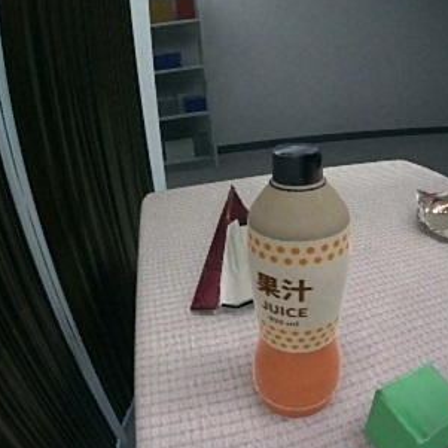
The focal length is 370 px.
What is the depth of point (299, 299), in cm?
20.3
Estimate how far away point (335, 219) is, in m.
0.192
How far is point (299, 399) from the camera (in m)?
0.239
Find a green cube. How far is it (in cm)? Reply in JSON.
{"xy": [414, 417], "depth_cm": 18.6}
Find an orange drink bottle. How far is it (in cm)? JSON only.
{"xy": [311, 259], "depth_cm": 19.2}
